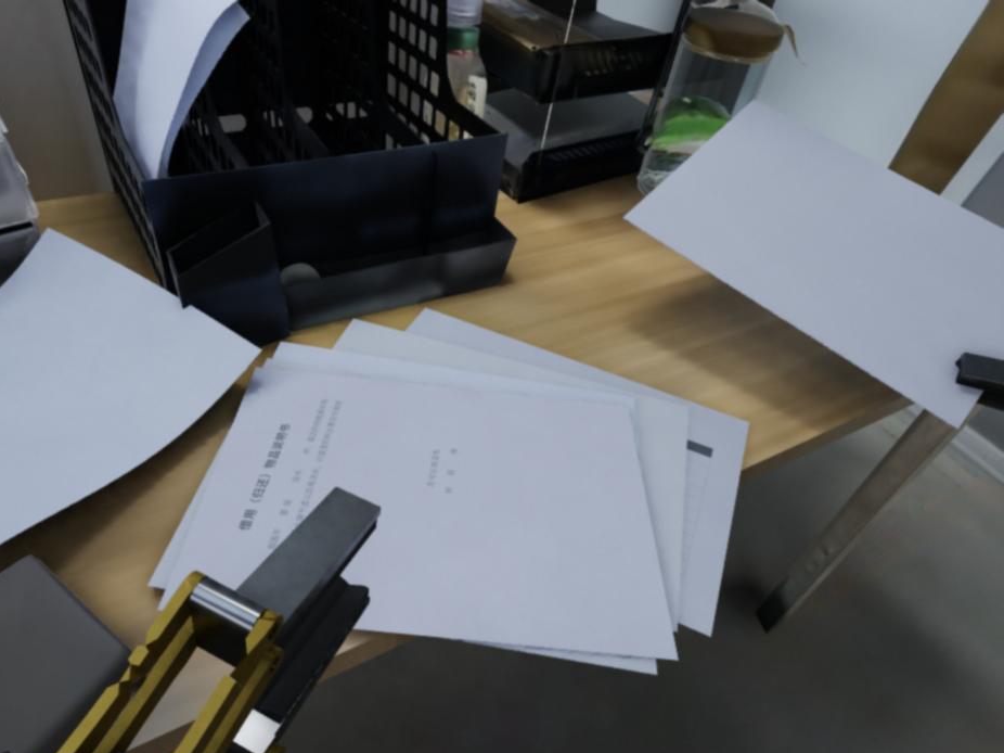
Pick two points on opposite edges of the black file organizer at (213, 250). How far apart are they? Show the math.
True span ≈ 34.6 cm
Edges: (112, 186), (455, 97)
Span in the image = √((455 − 112)² + (186 − 97)²) = 354 px
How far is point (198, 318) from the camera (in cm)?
49.7
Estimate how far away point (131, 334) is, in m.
0.49
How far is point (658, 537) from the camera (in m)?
0.45
